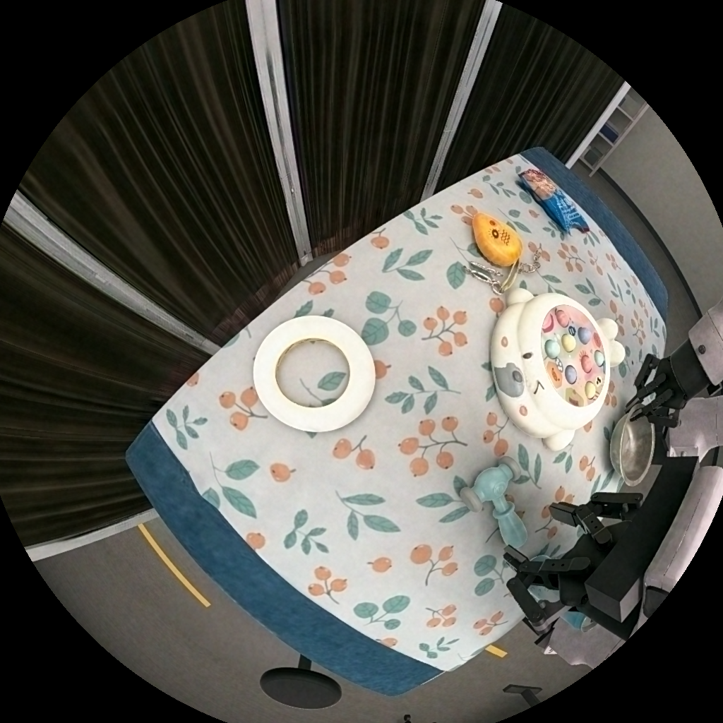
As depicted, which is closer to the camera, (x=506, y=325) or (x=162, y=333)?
(x=506, y=325)

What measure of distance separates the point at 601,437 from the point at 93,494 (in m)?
0.922

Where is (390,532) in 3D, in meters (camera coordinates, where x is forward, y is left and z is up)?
(0.258, -0.033, -0.194)

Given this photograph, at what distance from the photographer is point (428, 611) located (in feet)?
0.758

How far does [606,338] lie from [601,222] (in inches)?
16.41

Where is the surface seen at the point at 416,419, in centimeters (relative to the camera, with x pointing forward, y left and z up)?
(29.0, -6.2, -6.5)

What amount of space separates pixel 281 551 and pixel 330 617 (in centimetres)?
12.1

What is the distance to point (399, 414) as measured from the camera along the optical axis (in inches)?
11.41

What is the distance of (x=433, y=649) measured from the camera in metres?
0.212

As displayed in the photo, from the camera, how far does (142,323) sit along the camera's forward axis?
468 mm

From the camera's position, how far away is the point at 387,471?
0.903 ft

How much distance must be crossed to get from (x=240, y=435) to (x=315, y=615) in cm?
25.9

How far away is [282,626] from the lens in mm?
218

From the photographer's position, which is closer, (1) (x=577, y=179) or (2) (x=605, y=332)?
(2) (x=605, y=332)

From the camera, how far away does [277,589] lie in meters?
0.234

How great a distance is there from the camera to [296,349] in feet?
0.978

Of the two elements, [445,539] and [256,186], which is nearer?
[445,539]
